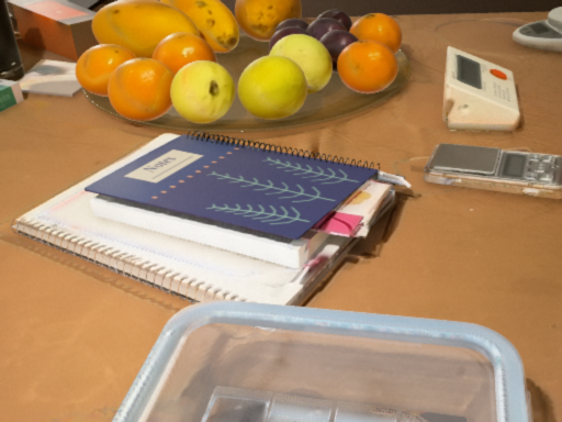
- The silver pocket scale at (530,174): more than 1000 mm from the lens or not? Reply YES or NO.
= NO
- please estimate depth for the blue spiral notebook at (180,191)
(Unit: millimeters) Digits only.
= 557
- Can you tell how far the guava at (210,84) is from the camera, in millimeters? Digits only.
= 721
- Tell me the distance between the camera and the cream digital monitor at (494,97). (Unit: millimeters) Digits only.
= 697
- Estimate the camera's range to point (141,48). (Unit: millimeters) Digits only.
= 892
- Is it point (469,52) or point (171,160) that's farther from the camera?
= point (469,52)
